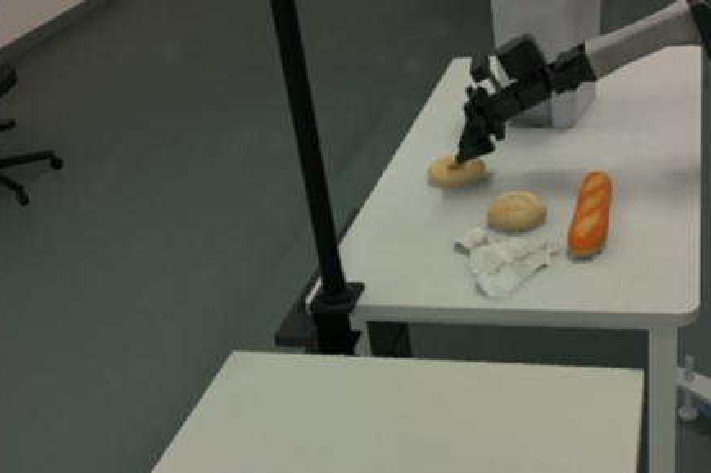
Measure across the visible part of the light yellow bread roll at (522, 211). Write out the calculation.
Real size ≈ 9.9 cm
Opposite edges: (488, 211), (547, 211)
Size in the image = 547 − 488 = 59 px
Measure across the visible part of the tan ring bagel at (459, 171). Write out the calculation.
Real size ≈ 11.0 cm
Opposite edges: (427, 171), (484, 171)
Size in the image = 484 − 427 = 57 px
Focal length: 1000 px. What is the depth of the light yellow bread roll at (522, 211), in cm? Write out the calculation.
Depth = focal length × real size ÷ size in the image = 1000 × 9.9 ÷ 59 = 167.8 cm
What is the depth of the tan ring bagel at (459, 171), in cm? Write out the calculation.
Depth = focal length × real size ÷ size in the image = 1000 × 11.0 ÷ 57 = 193.0 cm
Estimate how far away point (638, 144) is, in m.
1.945
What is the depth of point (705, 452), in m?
2.268
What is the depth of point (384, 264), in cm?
168.4
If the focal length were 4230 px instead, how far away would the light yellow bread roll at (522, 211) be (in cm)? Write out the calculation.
Depth = focal length × real size ÷ size in the image = 4230 × 9.9 ÷ 59 = 709.8 cm
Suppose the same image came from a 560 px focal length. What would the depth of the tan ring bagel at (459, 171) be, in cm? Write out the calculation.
Depth = focal length × real size ÷ size in the image = 560 × 11.0 ÷ 57 = 108.1 cm
